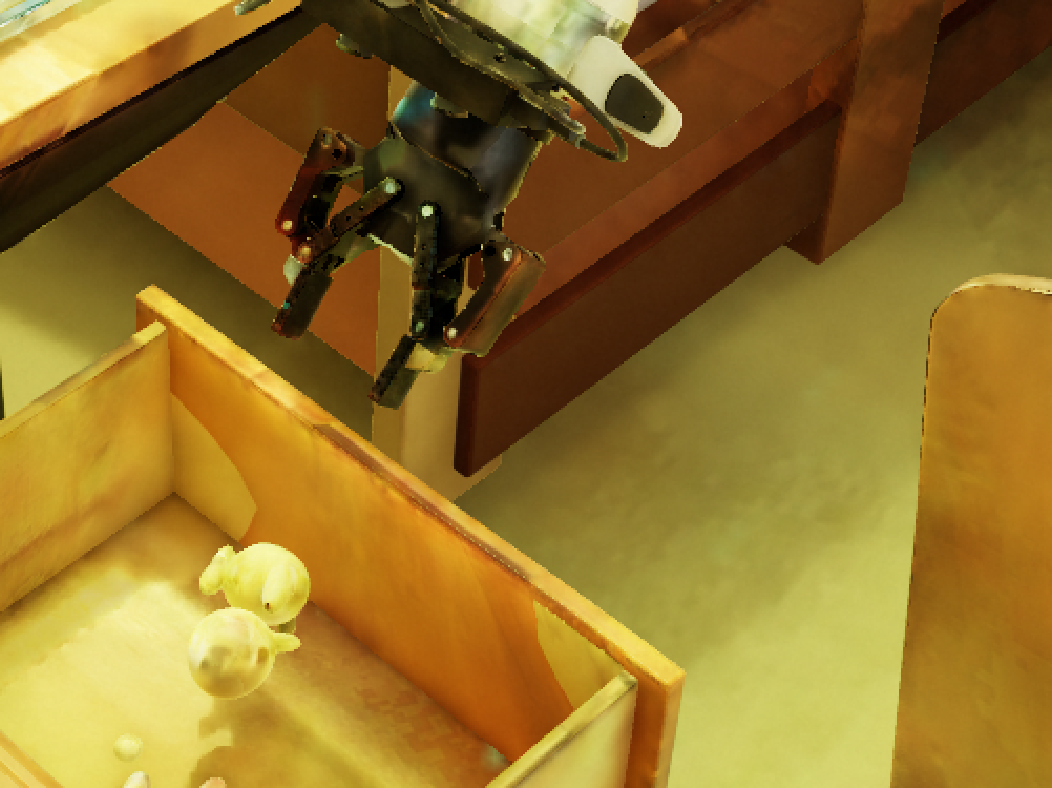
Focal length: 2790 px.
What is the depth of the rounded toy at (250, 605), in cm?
139.5
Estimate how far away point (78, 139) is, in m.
1.519
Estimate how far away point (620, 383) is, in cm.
240.6
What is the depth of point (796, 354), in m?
2.440
